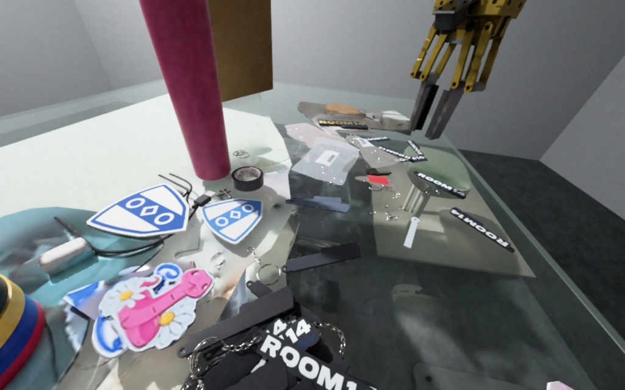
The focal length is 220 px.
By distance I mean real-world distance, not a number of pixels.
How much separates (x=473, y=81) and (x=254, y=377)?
364 millimetres

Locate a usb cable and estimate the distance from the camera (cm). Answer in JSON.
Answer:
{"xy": [114, 251], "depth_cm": 22.6}

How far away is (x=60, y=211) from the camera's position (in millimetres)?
271

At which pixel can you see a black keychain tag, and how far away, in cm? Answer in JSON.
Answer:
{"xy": [273, 300], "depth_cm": 19.2}

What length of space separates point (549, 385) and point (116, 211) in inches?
18.49

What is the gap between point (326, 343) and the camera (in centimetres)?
18.1

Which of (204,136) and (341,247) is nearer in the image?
(341,247)

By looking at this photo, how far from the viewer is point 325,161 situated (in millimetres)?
398

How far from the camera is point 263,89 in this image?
2.755 feet

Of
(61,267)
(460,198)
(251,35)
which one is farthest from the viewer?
(251,35)

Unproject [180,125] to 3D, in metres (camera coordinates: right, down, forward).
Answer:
(-0.184, -0.097, 0.300)

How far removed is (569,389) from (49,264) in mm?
459

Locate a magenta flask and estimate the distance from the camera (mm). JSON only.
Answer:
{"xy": [184, 33], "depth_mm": 233}

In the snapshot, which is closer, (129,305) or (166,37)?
(129,305)

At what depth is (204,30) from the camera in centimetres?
24.6

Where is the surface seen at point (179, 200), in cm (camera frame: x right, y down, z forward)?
(-18.4, 0.8, 29.9)

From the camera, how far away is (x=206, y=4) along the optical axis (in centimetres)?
24.3

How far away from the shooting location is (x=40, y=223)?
25.3 cm

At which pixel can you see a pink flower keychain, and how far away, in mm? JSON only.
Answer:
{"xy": [177, 309], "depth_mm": 182}

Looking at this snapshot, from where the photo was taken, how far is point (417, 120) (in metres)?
0.337

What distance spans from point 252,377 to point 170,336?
0.074 m
